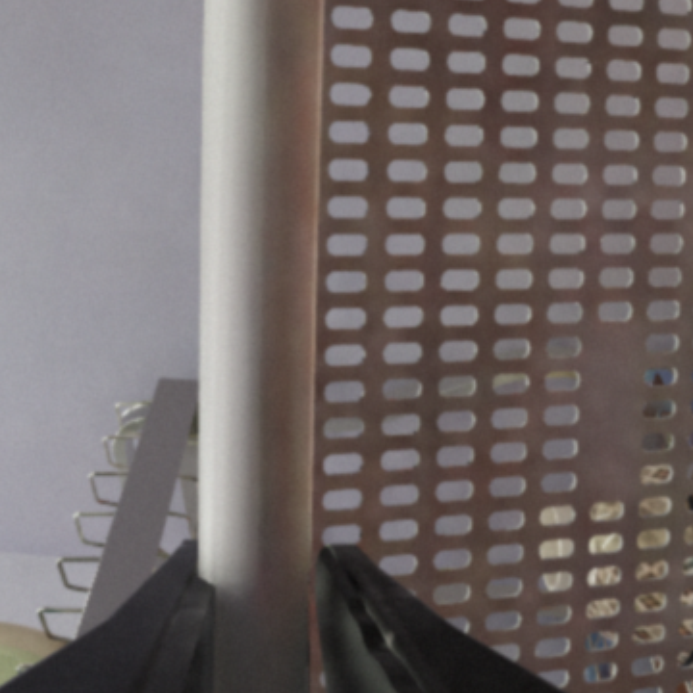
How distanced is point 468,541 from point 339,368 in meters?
0.06

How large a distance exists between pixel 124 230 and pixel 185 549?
42.3 centimetres

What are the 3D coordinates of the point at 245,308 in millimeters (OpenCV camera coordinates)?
(-11, -4, 83)

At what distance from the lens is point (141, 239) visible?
19.66 inches

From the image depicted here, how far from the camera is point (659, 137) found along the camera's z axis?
1.449 feet

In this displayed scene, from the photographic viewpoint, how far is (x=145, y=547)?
418 mm

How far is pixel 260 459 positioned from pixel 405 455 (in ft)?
1.81

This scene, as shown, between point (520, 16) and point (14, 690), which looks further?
point (520, 16)

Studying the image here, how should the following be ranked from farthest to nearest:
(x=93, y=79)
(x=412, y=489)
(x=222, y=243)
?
1. (x=412, y=489)
2. (x=93, y=79)
3. (x=222, y=243)

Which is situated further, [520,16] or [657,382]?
[657,382]

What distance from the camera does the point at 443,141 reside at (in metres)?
0.20

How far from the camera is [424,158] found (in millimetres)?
198

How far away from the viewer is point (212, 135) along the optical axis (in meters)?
0.08

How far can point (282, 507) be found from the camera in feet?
0.29

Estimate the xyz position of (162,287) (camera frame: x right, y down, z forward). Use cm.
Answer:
(-12.9, -4.1, 52.7)

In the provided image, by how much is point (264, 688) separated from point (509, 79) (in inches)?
6.45

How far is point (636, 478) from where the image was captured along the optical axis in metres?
0.24
